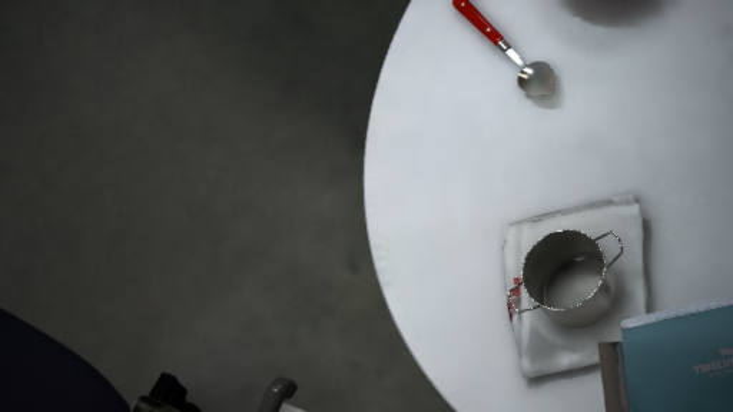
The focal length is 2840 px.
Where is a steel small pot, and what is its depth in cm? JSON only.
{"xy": [583, 298], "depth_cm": 305.3}
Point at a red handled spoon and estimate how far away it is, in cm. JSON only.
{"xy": [536, 72], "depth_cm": 319.9}
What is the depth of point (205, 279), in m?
4.131
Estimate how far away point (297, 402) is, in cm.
399.7
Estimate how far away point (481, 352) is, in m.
3.086
